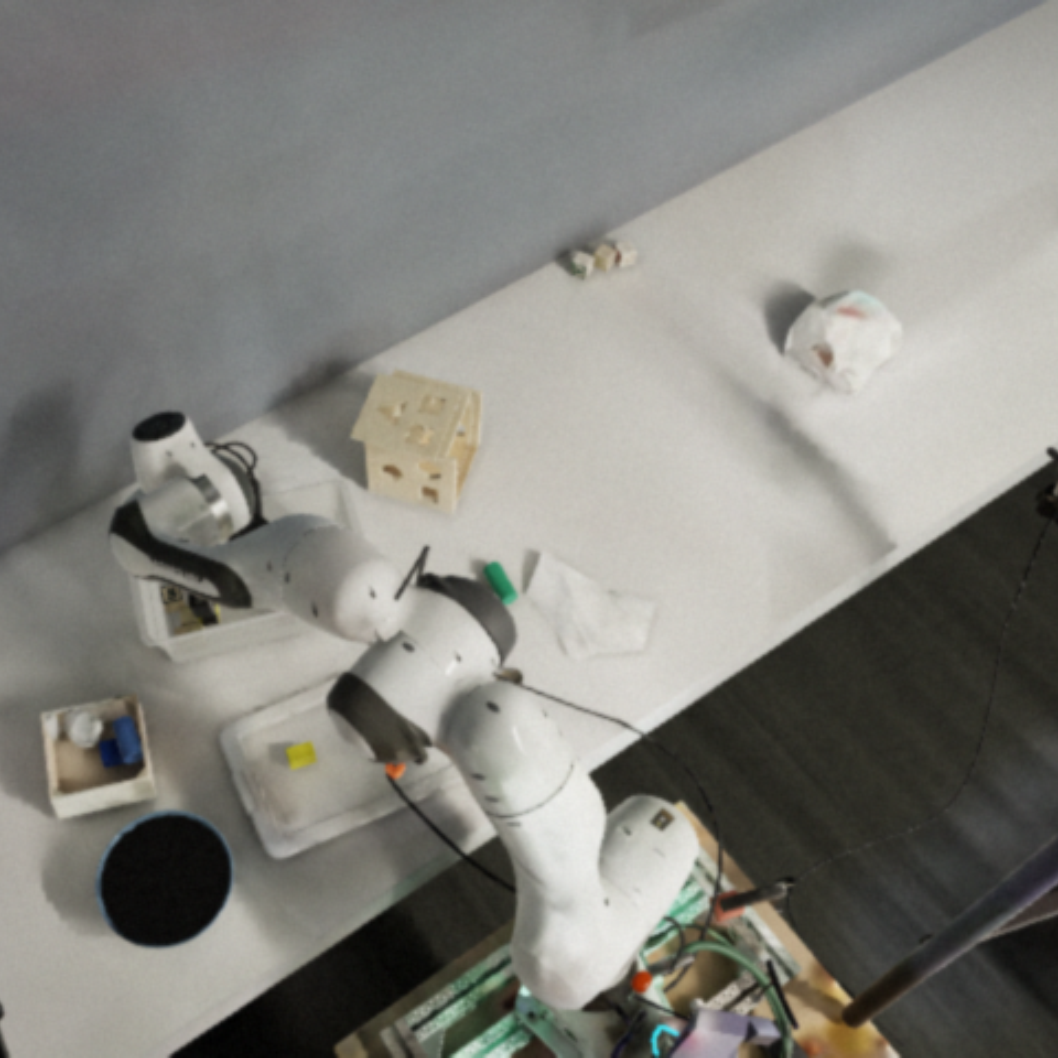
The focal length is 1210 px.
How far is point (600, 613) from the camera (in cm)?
177.0
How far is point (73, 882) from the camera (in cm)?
159.6
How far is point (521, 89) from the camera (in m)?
1.78
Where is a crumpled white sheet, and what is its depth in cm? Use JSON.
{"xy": [578, 607], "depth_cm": 177.6}
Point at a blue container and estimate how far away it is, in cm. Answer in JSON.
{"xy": [153, 871], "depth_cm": 153.7}
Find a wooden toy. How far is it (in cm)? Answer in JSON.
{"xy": [373, 419], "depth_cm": 180.3}
